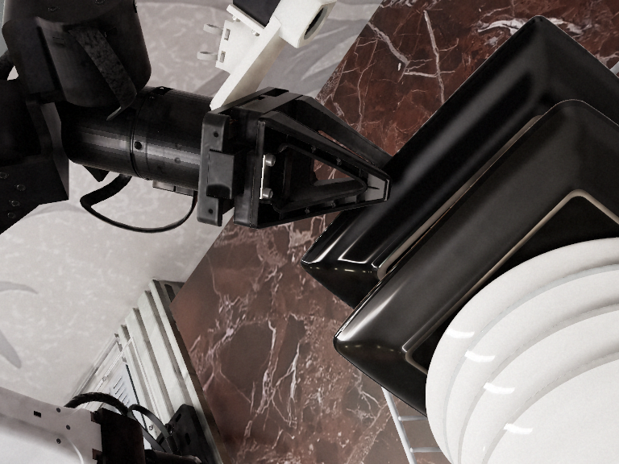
Along the viewing direction, how far away is the point at (x=242, y=362)?

Somewhere near 953 mm.

Along the viewing direction, how far away is the point at (x=396, y=179)?

Somewhere near 527 mm.

Along the viewing direction, how far away is the point at (x=416, y=114)?

Somewhere near 874 mm.

Along the viewing direction, how far away is the point at (x=252, y=234)?

Somewhere near 1024 mm.

Along the viewing direction, how far away is the point at (x=483, y=101)?

Somewhere near 497 mm.

